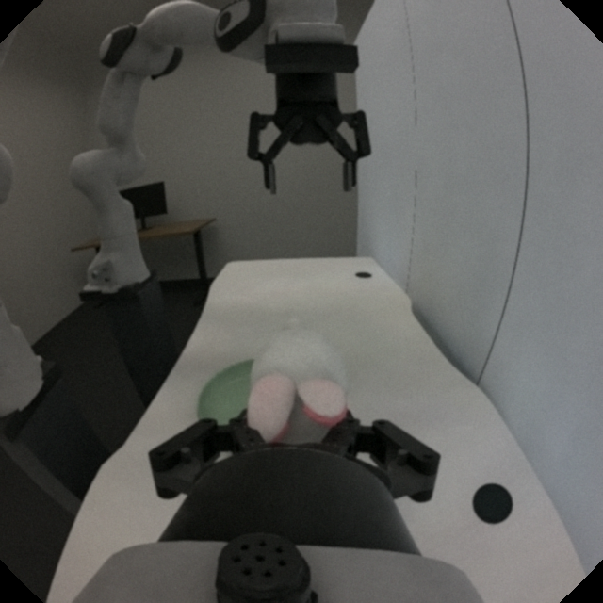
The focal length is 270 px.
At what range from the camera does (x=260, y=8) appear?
18.8 cm

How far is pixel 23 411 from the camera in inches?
8.98

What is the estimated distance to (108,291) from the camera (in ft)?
2.023

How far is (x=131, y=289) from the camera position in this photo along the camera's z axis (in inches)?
24.72

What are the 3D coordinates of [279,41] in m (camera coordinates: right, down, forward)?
(-0.021, -0.246, 0.175)

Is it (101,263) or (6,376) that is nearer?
(6,376)

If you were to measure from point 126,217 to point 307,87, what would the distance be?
23.90 inches

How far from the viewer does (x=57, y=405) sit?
0.303 metres

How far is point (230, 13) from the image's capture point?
20.1 cm

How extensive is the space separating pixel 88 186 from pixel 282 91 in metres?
0.556

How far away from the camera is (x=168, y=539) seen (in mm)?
37

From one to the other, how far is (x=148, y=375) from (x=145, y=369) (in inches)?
0.93

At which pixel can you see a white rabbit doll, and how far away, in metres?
[290, 403], 0.146 metres

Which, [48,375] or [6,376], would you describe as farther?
[48,375]

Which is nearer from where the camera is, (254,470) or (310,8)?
(254,470)

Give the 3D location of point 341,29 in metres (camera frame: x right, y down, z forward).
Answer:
(0.038, -0.256, 0.164)

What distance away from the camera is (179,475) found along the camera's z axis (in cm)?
9.6

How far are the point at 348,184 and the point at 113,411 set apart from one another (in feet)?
5.474
